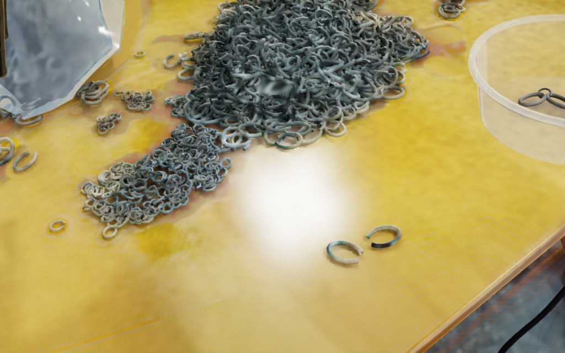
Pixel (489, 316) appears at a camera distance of 0.812 m.
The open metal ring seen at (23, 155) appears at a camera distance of 0.370 m.
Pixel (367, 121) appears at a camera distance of 0.368 m.
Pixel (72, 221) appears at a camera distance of 0.325 m.
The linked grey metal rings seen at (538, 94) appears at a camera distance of 0.362 m.
